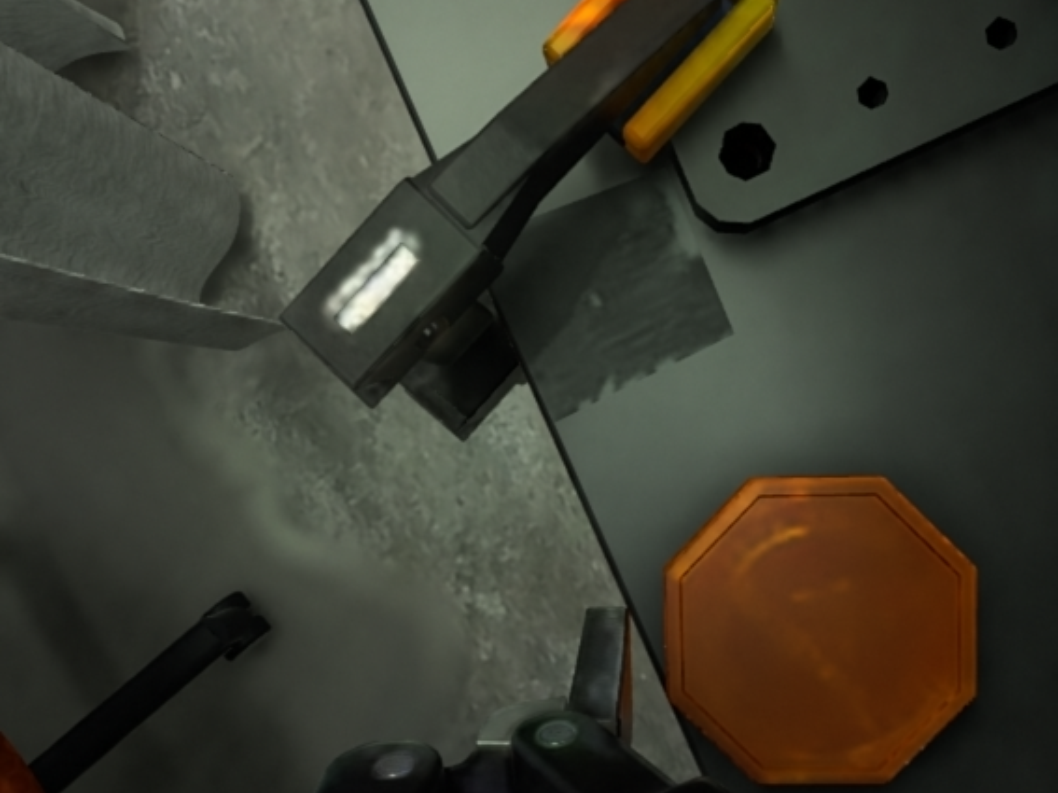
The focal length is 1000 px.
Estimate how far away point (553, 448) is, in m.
1.018
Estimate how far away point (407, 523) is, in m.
1.036
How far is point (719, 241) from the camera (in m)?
0.205
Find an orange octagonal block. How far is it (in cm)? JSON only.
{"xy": [821, 603], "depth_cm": 20.4}
